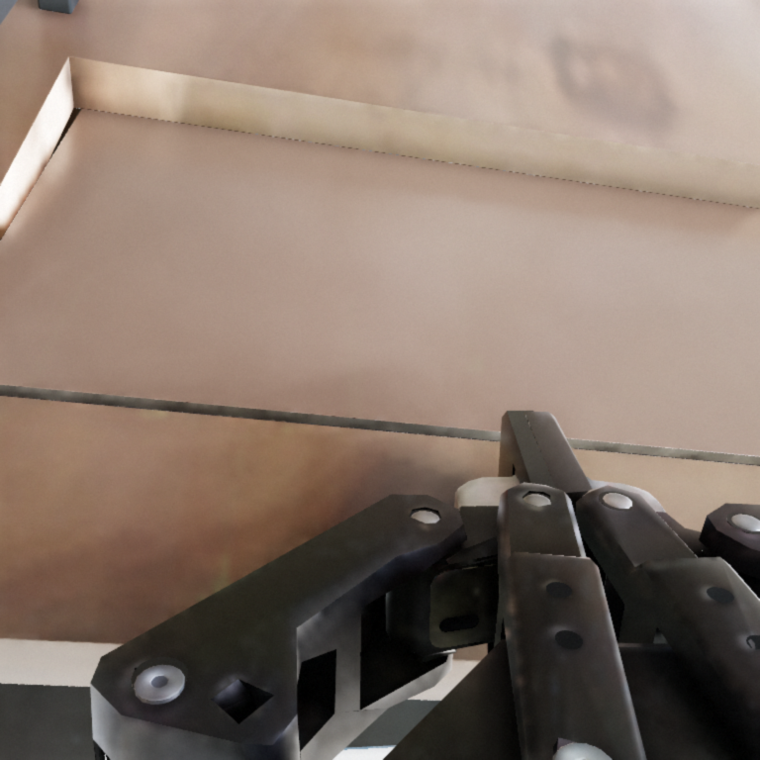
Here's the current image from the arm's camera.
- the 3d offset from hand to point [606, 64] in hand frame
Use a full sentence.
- The move is 7.1 centimeters to the right, 8.2 centimeters up and 22.7 centimeters forward.
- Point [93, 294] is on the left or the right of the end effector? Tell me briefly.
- Hmm, left.
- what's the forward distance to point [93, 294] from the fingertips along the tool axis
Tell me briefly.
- Close to 4.2 centimeters.
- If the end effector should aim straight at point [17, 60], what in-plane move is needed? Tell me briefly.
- About 15.1 centimeters to the left and 8.2 centimeters up.
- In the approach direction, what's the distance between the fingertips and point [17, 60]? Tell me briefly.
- Approximately 13.1 centimeters.
